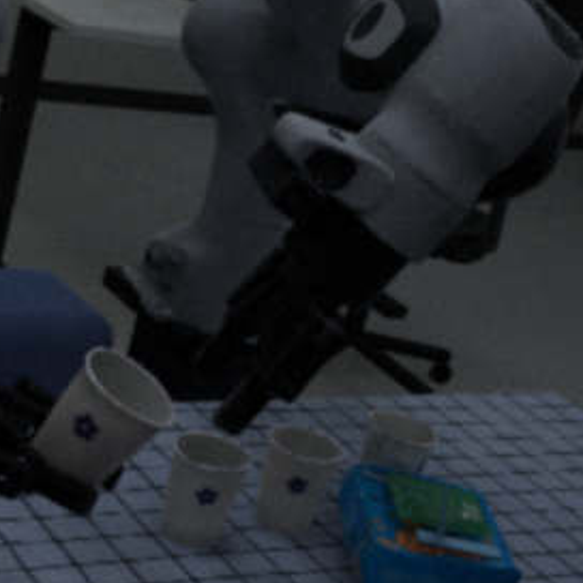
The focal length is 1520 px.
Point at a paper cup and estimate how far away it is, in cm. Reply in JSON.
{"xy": [395, 444], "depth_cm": 145.4}
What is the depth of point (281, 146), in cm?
97.7
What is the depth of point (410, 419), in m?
1.512
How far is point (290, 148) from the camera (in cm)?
96.2
